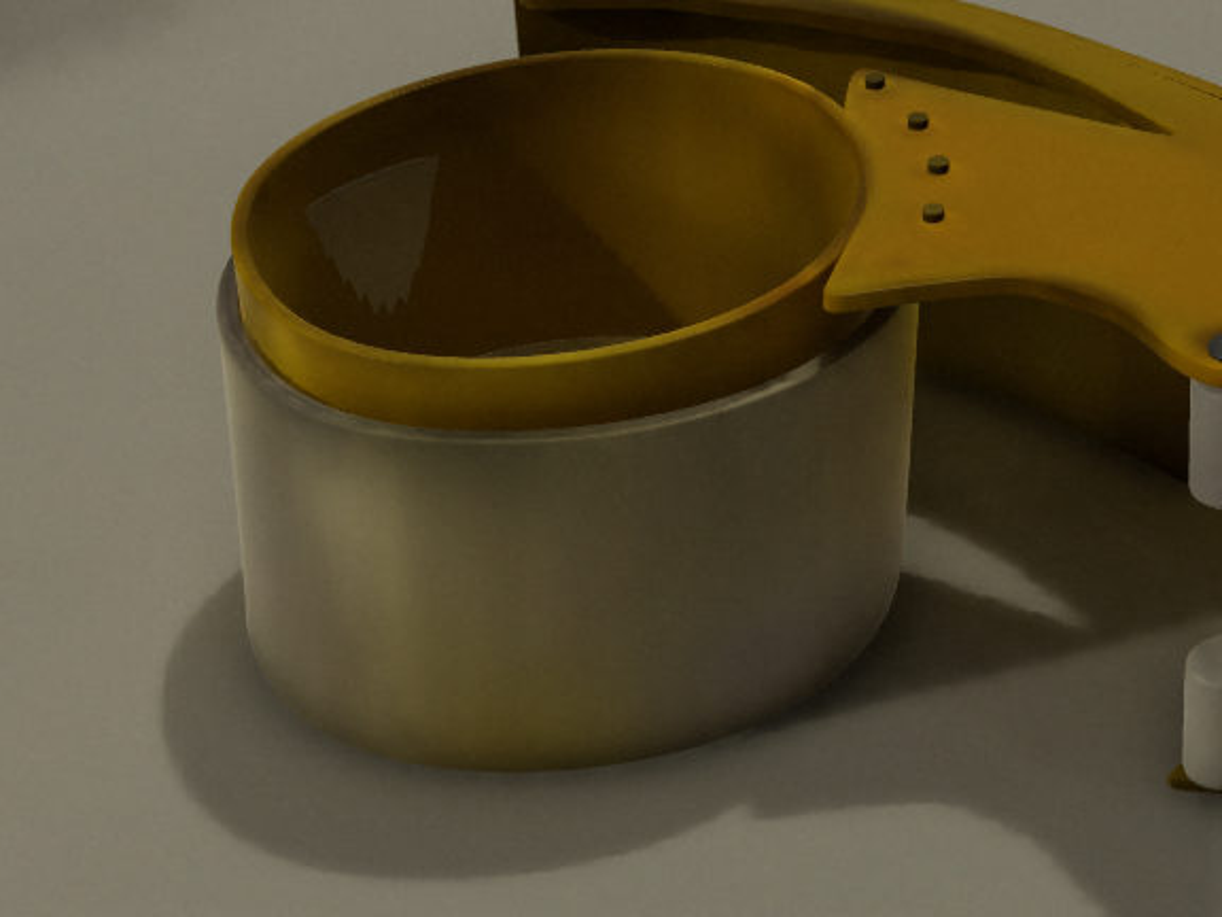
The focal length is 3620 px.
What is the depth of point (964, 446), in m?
0.460
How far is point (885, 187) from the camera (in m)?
0.407
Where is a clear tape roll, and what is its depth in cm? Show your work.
Pixel: (620, 656)
Endpoints: (235, 505), (903, 552)
Size in pixels = sqrt((903 - 235)^2 + (552 - 505)^2) = 670 px
Real size ≈ 7.8 cm
Distance = focal length * real size / size in pixels = 3620 * 7.8 / 670 = 42.1 cm
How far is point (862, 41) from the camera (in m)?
0.454
